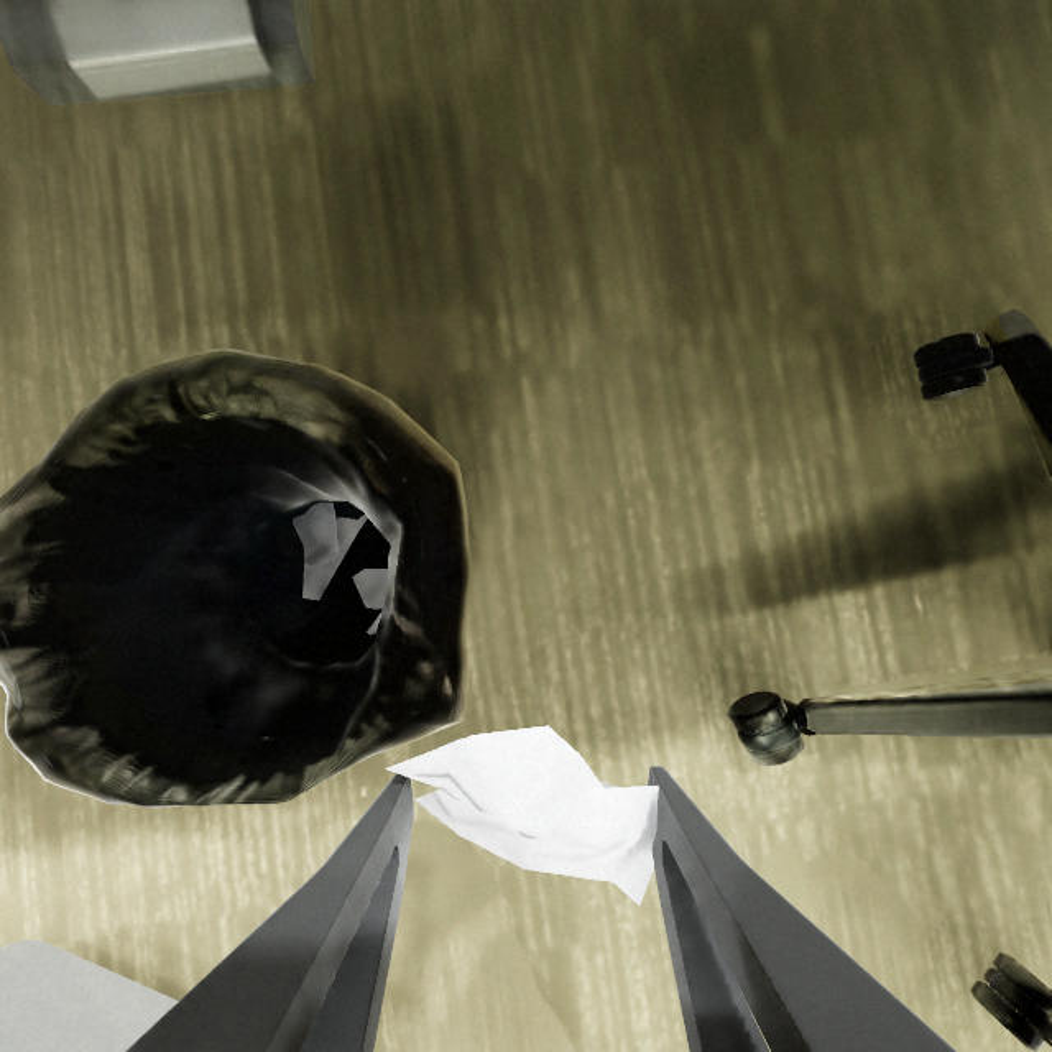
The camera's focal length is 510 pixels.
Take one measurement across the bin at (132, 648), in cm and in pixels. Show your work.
Physical size ≈ 25.0 cm
Opposite edges: (235, 348), (235, 805)
Size in the image = 805 - 348 = 457 px
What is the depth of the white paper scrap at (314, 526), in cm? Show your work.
Physical size ≈ 5.6 cm
Opposite edges: (312, 506), (319, 565)
Size in the image = sqrt((319 - 312)^2 + (565 - 506)^2) = 59 px
Depth = focal length * physical size / size in the image = 510 * 5.6 / 59 = 48.4 cm
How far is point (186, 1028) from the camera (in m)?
0.062
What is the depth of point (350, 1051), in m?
0.092
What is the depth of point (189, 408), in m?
0.283
